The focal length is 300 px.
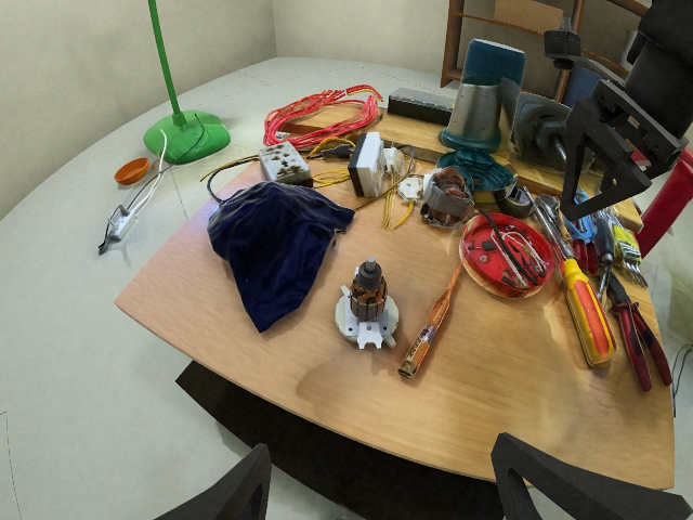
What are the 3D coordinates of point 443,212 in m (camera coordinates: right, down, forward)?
(0.113, -0.055, 0.339)

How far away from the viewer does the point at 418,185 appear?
38.8 cm

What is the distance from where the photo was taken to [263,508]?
0.255 feet

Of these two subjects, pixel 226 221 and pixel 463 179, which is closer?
pixel 226 221

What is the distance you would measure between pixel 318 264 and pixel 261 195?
8.9 centimetres

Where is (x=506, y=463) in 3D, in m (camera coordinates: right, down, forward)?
(0.058, 0.074, 0.083)

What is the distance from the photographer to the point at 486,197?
345mm

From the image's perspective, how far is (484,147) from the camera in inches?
15.54

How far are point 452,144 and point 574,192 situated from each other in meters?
0.277

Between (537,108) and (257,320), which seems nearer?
(257,320)

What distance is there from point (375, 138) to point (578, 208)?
12.05 inches

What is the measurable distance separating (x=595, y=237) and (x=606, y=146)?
0.249 meters

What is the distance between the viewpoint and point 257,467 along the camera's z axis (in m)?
0.078

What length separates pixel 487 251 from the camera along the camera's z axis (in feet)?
1.031

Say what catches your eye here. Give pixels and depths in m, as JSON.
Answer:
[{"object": "grey motor stator", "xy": [440, 206], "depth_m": 0.331}, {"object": "orange screwdriver", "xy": [433, 320], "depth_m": 0.249}, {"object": "navy cloth", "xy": [265, 244], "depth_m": 0.271}, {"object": "copper rotor", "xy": [364, 303], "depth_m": 0.225}, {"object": "long grey black box", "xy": [412, 99], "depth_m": 0.496}]

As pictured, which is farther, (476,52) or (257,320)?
(476,52)

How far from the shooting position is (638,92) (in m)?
0.107

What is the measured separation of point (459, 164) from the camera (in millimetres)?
418
